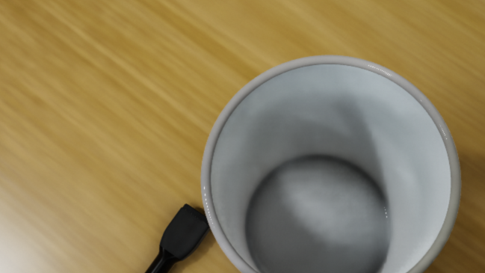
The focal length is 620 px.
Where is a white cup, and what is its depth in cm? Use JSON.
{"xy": [338, 164], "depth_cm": 32.9}
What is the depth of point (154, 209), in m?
0.330
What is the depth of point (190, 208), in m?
0.319
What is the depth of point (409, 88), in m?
0.220
